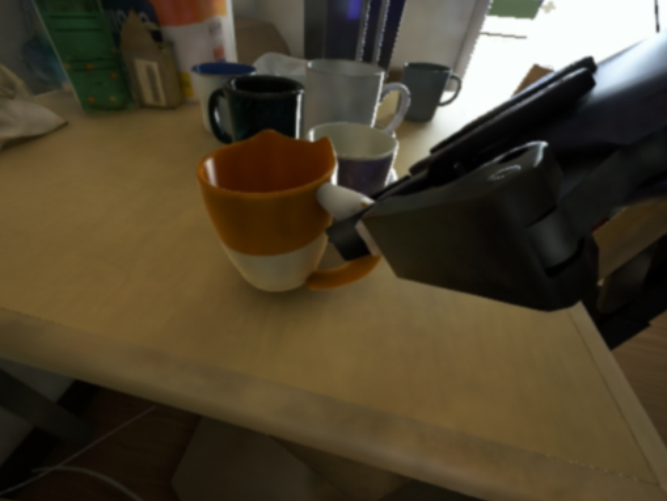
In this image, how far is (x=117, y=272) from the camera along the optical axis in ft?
0.733

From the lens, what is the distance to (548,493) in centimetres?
15.6

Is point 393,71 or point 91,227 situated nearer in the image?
point 91,227

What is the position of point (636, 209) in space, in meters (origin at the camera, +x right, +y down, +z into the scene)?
(0.331, -0.045, 0.344)

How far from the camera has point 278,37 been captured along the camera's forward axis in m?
1.285

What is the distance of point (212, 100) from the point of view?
0.370m

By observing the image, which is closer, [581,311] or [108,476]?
[581,311]

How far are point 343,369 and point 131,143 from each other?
44.7 centimetres

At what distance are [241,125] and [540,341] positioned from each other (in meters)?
0.373

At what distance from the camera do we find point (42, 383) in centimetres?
65.5

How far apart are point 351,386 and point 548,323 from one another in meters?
0.171

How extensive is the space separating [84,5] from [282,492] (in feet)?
3.496

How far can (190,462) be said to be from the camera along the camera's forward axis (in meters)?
0.725

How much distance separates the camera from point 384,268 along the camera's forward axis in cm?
26.4

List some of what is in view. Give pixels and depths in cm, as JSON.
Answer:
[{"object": "grey mug", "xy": [429, 92], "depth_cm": 55.0}, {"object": "green bottle", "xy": [83, 15], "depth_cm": 40.0}, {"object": "small brown carton", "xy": [150, 64], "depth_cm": 47.2}, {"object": "large white mug", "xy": [341, 81], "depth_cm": 29.2}]

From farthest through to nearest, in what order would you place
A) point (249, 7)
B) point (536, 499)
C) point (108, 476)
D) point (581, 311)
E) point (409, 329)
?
1. point (249, 7)
2. point (108, 476)
3. point (581, 311)
4. point (409, 329)
5. point (536, 499)

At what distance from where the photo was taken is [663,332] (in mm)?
1295

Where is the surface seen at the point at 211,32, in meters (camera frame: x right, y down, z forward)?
(-0.251, -0.441, 0.560)
